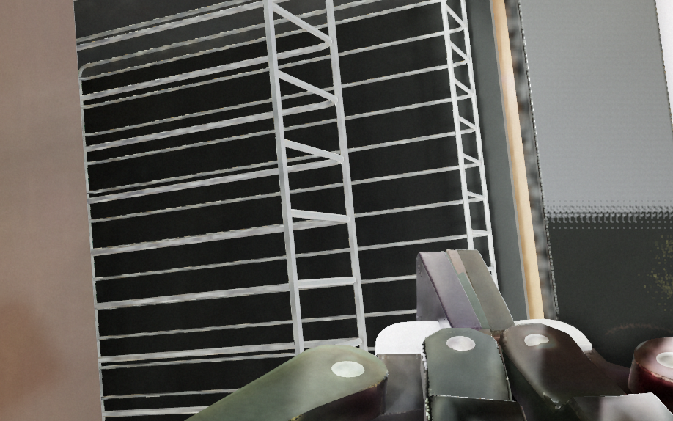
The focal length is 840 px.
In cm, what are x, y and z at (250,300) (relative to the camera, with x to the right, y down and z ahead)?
(-10.3, 10.7, 100.9)

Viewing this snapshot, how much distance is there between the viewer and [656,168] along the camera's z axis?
14.2 centimetres

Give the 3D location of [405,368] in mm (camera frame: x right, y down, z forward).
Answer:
(11, 24, 130)

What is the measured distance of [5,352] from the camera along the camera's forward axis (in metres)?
0.132

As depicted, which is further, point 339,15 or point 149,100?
point 149,100

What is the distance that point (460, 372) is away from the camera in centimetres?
11.7

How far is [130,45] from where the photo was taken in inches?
39.20

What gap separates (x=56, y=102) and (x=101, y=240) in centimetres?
98.1

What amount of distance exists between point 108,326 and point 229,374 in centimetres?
18.4

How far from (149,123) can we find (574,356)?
36.86 inches

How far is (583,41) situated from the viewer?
146 mm

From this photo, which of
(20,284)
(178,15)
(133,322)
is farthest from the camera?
(133,322)

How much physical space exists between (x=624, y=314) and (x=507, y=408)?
0.050 m

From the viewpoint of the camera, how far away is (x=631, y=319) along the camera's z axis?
14.2 centimetres

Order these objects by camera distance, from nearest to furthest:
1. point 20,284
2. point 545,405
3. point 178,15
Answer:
point 545,405, point 20,284, point 178,15

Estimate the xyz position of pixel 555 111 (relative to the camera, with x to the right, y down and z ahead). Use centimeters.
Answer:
(3.8, -1.7, 14.6)

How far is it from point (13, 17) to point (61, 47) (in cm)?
1.2

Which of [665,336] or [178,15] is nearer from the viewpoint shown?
[665,336]

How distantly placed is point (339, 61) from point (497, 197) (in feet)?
0.804

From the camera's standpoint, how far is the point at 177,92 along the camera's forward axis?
1062 mm

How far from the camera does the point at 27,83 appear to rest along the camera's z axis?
14.4cm

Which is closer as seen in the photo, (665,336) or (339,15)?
(665,336)

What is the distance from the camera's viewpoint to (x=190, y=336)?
103.8 centimetres
